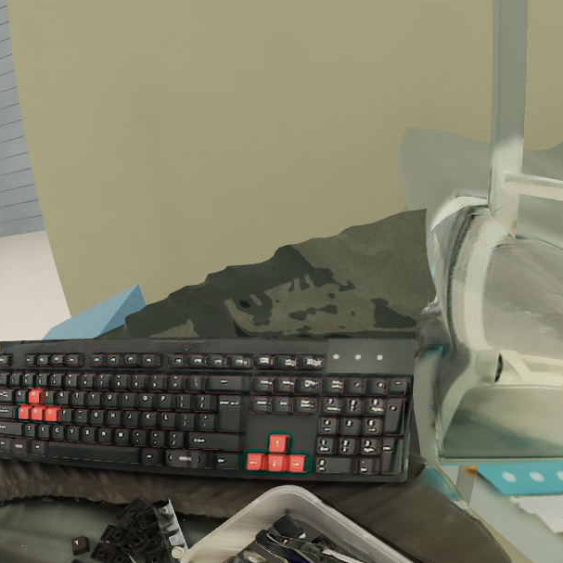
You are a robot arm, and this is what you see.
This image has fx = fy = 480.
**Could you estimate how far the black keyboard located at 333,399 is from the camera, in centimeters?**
Roughly 40.4 cm.

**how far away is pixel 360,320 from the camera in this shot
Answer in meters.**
Roughly 0.537 m.

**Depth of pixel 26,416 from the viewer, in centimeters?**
Roughly 44.7 cm.

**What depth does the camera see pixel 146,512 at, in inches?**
Roughly 14.6 in.

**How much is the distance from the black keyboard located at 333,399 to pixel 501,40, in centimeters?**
Roughly 32.3 cm.

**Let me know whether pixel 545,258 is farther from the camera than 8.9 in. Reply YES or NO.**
YES.

